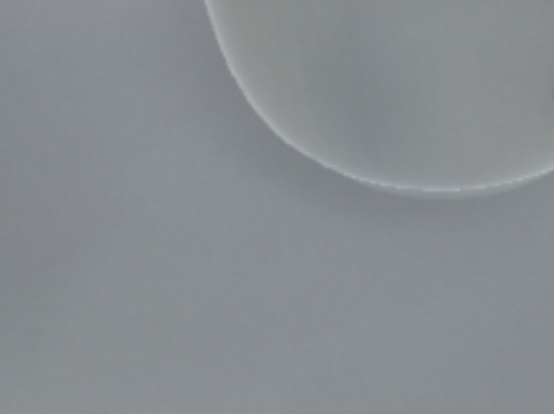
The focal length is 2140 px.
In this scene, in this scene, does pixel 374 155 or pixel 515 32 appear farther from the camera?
pixel 374 155

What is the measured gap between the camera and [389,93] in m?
0.394

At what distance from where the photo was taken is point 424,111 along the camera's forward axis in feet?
1.299

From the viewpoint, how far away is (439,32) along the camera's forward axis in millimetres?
383

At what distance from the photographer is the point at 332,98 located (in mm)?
401

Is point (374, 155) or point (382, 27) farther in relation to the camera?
point (374, 155)

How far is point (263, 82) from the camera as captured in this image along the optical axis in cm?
41.3

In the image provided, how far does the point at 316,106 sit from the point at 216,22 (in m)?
0.030

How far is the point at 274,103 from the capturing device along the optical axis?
41.5 centimetres

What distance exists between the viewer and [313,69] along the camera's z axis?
1.306ft

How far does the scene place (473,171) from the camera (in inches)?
16.15

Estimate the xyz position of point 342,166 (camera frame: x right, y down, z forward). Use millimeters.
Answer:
(13, -8, 419)

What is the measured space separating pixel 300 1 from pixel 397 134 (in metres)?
0.033

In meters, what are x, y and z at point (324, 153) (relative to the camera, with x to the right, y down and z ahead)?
(0.009, -0.010, 0.418)

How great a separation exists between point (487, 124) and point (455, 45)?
21 millimetres

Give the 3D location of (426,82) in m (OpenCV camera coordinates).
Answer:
(0.027, -0.023, 0.391)

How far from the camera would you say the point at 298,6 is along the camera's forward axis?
0.390 metres
